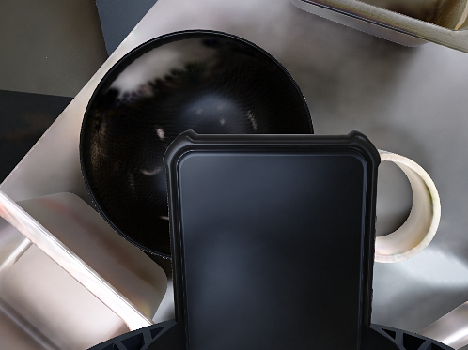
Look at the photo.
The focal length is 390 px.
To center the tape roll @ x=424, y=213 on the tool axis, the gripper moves 5.0 in to the right and 1.1 in up.
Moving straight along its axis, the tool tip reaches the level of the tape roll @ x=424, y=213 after 6.6 in.
